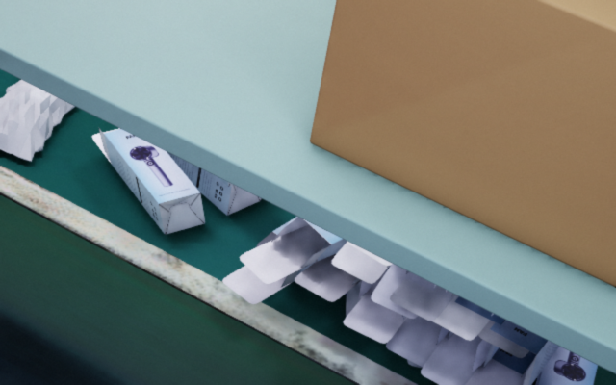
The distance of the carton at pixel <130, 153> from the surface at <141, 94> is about 73 cm.
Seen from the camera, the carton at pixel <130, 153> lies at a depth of 168 cm.
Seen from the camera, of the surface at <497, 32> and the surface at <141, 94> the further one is the surface at <141, 94>.
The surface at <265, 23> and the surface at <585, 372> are 65 cm apart.
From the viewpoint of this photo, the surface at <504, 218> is 89 cm away.
